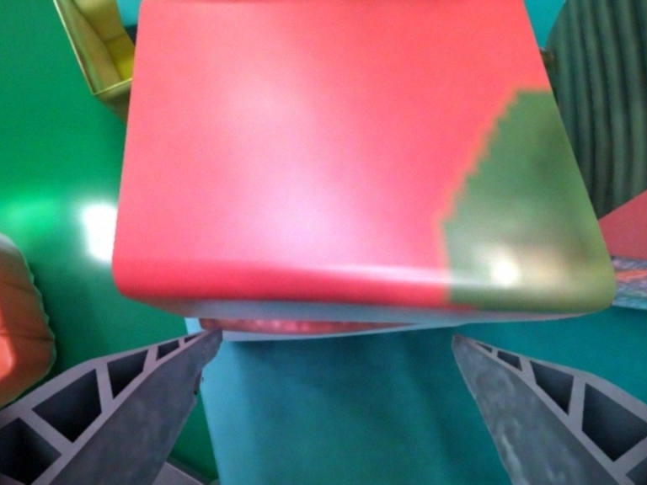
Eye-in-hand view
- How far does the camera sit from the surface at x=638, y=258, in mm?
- roughly 159 mm
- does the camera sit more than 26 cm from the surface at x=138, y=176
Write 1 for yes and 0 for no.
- 0
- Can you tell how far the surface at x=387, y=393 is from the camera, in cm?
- roughly 22.0 cm
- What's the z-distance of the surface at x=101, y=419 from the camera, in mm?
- roughly 65 mm
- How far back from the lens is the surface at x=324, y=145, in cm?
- roughly 10.9 cm
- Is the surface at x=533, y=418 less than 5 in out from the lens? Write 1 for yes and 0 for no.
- 1
